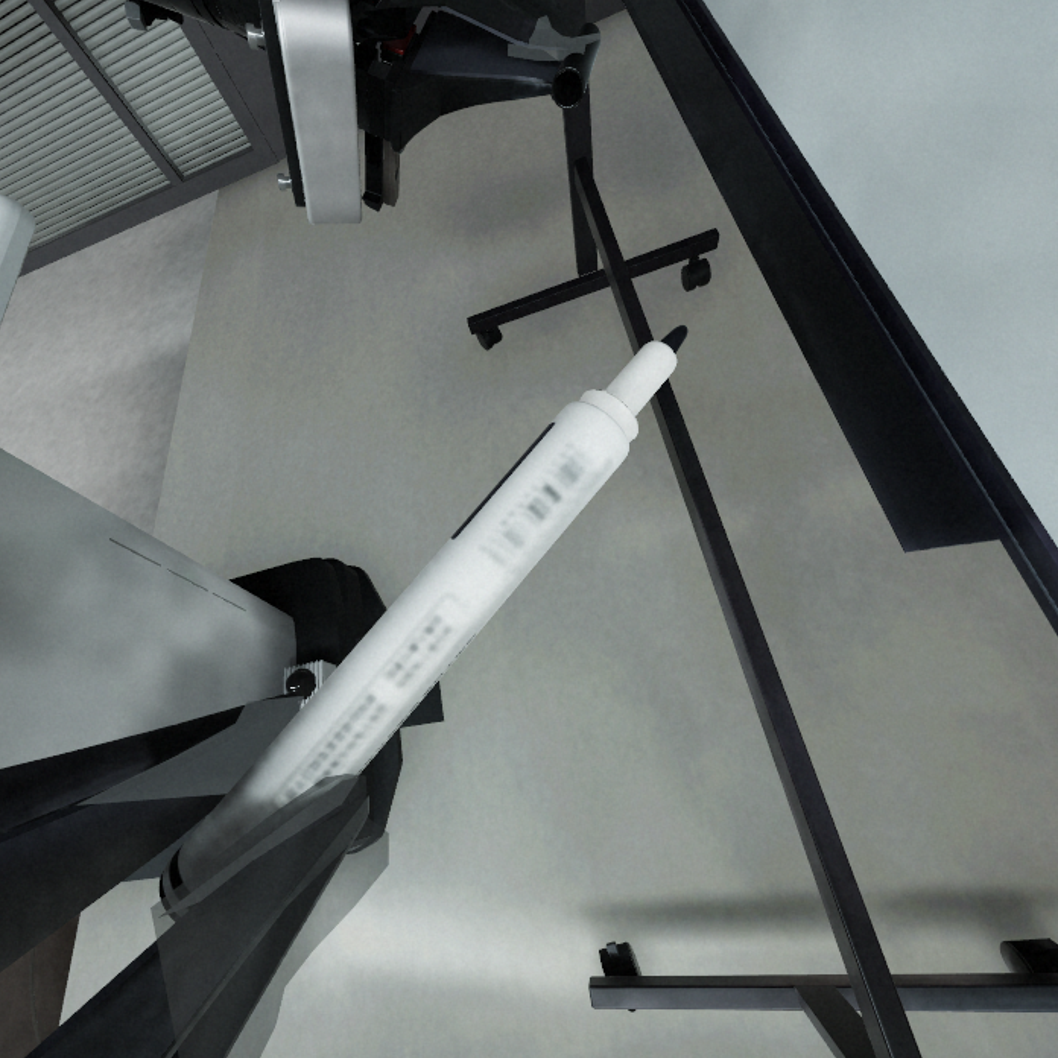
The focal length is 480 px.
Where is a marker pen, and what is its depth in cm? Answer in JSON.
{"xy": [332, 747], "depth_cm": 7.8}
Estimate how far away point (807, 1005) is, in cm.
50.6
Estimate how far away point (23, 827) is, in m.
0.06
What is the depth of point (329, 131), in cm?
17.1
